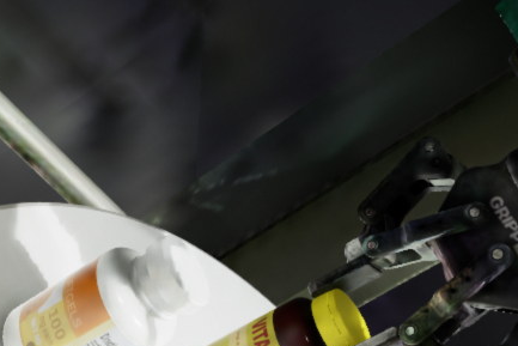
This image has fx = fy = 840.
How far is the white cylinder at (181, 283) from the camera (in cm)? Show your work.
True size ≈ 4.0 cm
Edges: (158, 240), (196, 309)
Size in pixels = √((196 - 158)² + (309 - 240)²) = 79 px
Distance from the camera = focal length × true size / size in pixels = 840 × 4.0 / 79 = 42.5 cm
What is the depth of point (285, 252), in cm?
104.7
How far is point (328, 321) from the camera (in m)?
0.45
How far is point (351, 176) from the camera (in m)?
1.06
